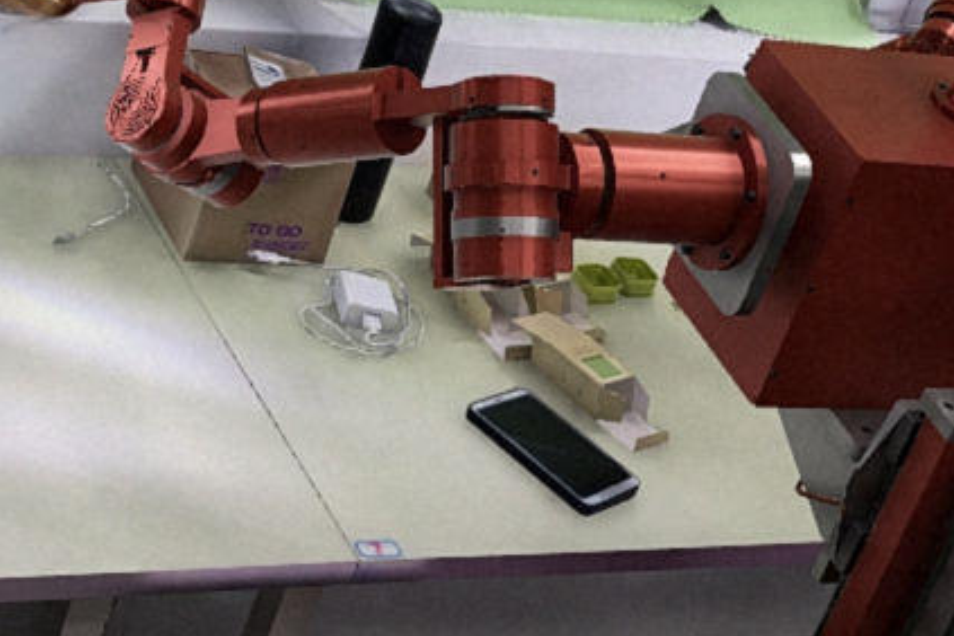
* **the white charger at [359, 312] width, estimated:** 0.06 m
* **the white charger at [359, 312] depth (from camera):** 2.93 m
